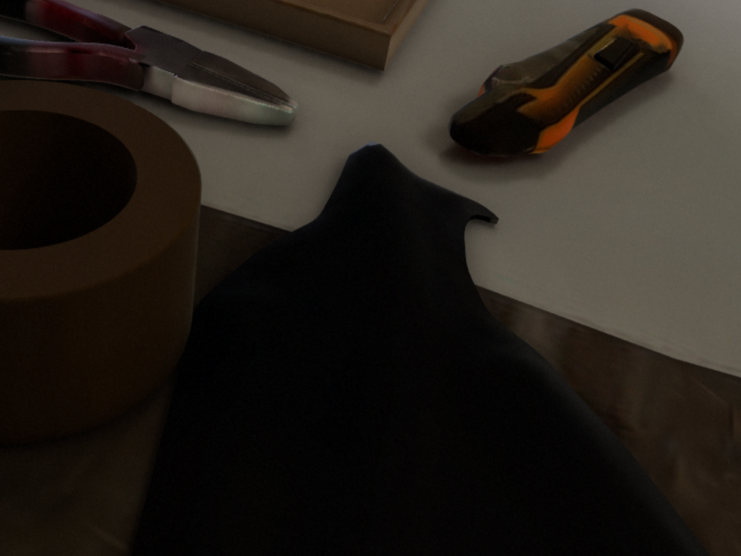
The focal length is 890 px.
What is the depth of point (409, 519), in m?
0.197
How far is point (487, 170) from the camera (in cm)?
33.4
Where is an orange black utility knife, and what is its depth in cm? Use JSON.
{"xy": [583, 84], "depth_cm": 35.6}
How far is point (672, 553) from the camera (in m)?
0.203
